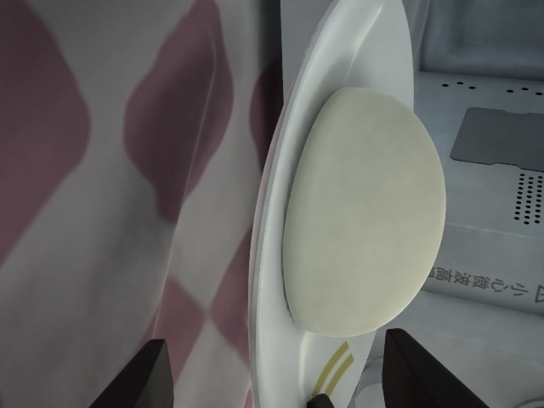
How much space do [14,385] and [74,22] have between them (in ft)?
0.382

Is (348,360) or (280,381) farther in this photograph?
(348,360)

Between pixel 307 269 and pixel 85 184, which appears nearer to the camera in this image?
pixel 307 269

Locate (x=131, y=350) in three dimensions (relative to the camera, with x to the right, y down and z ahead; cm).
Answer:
(-5.5, 5.8, 23.3)

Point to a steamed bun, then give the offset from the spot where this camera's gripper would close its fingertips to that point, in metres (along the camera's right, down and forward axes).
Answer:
(359, 201), offset (0.024, -0.029, 0.057)

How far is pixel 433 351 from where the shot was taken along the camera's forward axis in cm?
31.4

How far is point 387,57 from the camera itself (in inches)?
8.71

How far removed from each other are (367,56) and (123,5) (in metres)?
0.088

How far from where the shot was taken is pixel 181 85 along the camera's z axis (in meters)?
0.240

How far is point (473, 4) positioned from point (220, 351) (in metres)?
0.366

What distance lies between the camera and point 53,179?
18.8 centimetres

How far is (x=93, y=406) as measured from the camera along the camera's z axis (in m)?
0.082

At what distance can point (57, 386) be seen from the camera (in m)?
0.207

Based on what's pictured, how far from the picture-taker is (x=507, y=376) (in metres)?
0.303

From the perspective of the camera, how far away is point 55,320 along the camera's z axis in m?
0.201

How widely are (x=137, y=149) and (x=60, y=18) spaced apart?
60 millimetres

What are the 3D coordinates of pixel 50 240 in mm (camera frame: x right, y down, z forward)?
(-72, 12, 192)

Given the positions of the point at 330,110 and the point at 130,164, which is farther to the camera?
the point at 130,164
